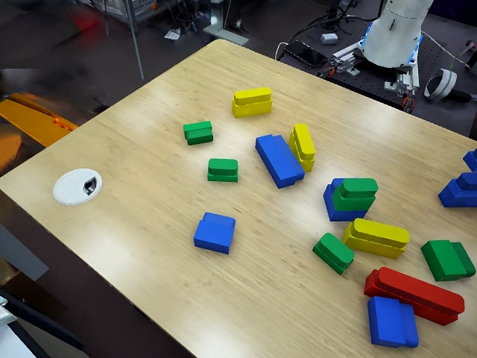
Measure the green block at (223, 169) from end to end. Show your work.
Actual size ≈ 6.2 cm
Opposite edges: (208, 169), (238, 170)
Apparent size = √((238 - 208)² + (170 - 169)²) = 30 px
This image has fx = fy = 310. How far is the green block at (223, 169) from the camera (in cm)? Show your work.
Distance from the camera = focal length × actual size / apparent size = 310 × 6.2 / 30 = 64.1 cm
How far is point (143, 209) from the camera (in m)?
0.61
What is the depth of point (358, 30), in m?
1.17
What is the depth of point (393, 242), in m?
0.53
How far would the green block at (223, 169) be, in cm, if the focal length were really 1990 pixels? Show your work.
Distance from the camera = focal length × actual size / apparent size = 1990 × 6.2 / 30 = 411.3 cm
